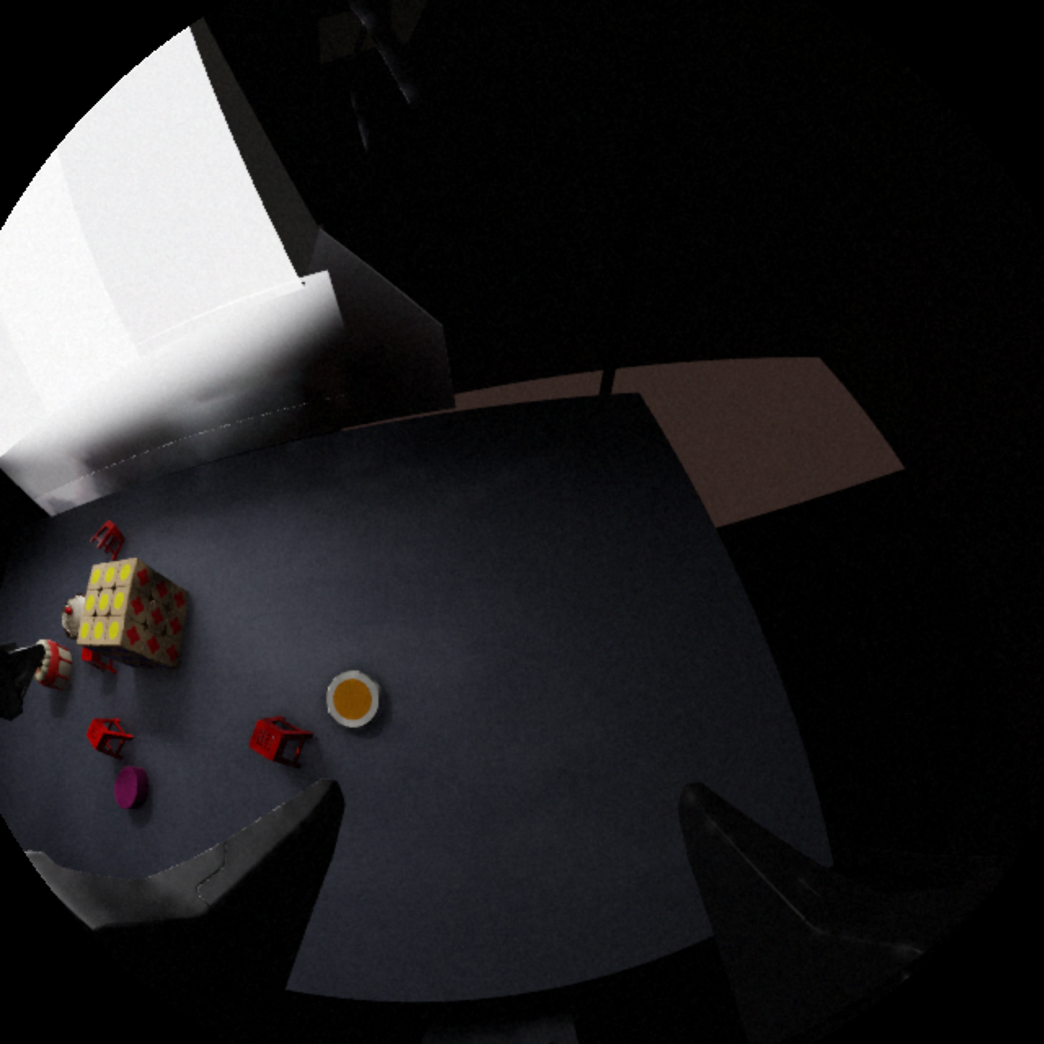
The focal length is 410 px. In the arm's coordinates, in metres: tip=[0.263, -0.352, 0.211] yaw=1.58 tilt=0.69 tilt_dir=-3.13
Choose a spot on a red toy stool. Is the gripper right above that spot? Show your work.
Red toy stool: at (266, 725)
Spot straight below the gripper: (519, 761)
Gap right in the picture ≈ -0.193 m
Gap up in the picture ≈ 0.009 m
Picture right, in the arm's axes = (cos(yaw), sin(yaw)) = (cos(1.58), sin(1.58)) = (-0.009, 1.000)
Picture up, in the arm's axes = (-sin(yaw), cos(yaw)) = (-1.000, -0.009)
Move = gap right × picture right + gap up × picture up = -0.193 × (-0.009, 1.000) + 0.009 × (-1.000, -0.009) = (-0.007, -0.193) m
New position = tip + move = (0.263, -0.352) + (-0.007, -0.193) = (0.256, -0.545) m
Distance to move = √((-0.007)² + (-0.193)²) = 0.193 m
Lined up (within 0.02 m)? 0.193 ≥ 0.02, so no
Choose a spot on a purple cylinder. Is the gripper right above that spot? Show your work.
Purple cylinder: at (136, 780)
Spot straight below the gripper: (519, 761)
Gap right in the picture ≈ -0.376 m
Gap up in the picture ≈ -0.091 m
Picture right, in the arm's axes = (cos(yaw), sin(yaw)) = (cos(1.58), sin(1.58)) = (-0.009, 1.000)
Picture up, in the arm's axes = (-sin(yaw), cos(yaw)) = (-1.000, -0.009)
Move = gap right × picture right + gap up × picture up = -0.376 × (-0.009, 1.000) + (-0.091) × (-1.000, -0.009) = (0.094, -0.375) m
New position = tip + move = (0.263, -0.352) + (0.094, -0.375) = (0.357, -0.727) m
Distance to move = √(0.094² + (-0.375)²) = 0.387 m
Lined up (within 0.02 m)? 0.387 ≥ 0.02, so no
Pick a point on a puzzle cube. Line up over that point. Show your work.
Puzzle cube: at (144, 619)
Spot straight below the gripper: (519, 761)
Gap right in the picture ≈ -0.348 m
Gap up in the picture ≈ 0.073 m
Picture right, in the arm's axes = (cos(yaw), sin(yaw)) = (cos(1.58), sin(1.58)) = (-0.009, 1.000)
Picture up, in the arm's axes = (-sin(yaw), cos(yaw)) = (-1.000, -0.009)
Move = gap right × picture right + gap up × picture up = -0.348 × (-0.009, 1.000) + 0.073 × (-1.000, -0.009) = (-0.070, -0.349) m
New position = tip + move = (0.263, -0.352) + (-0.070, -0.349) = (0.193, -0.701) m
Distance to move = √((-0.070)² + (-0.349)²) = 0.356 m
Lined up before the move (within 0.02 m)? 0.356 ≥ 0.02, so no
